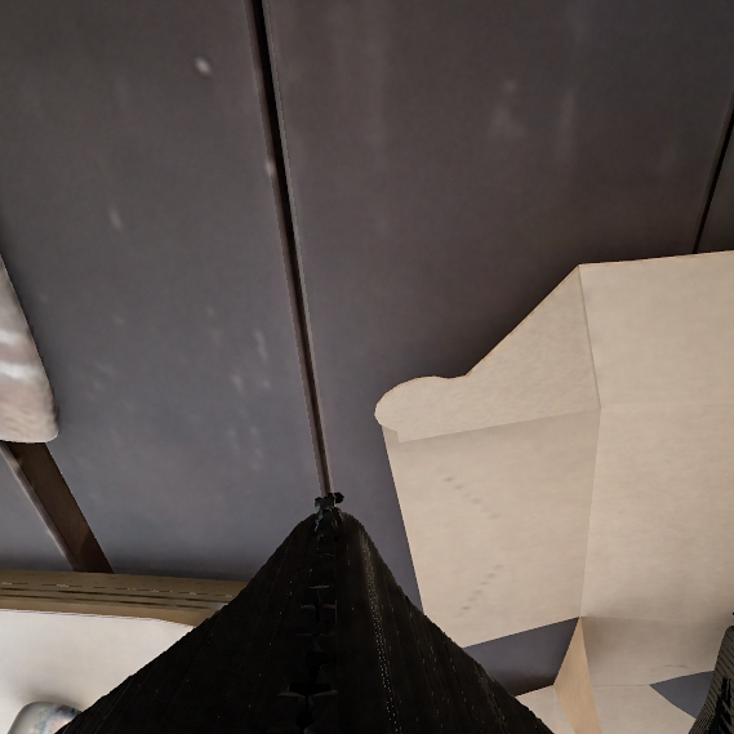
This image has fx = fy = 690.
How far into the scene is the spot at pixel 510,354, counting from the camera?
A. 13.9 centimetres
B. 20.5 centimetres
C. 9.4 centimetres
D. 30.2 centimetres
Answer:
A
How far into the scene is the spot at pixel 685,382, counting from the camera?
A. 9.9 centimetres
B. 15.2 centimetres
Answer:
B
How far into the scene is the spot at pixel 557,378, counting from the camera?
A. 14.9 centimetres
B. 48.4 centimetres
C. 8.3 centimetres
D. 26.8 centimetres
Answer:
A
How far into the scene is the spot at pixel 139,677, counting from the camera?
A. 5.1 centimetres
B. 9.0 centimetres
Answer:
A
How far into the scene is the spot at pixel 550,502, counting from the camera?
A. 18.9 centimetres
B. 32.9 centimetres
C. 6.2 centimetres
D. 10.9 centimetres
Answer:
A
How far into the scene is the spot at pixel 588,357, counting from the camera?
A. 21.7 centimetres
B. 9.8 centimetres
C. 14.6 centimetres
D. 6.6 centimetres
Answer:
C
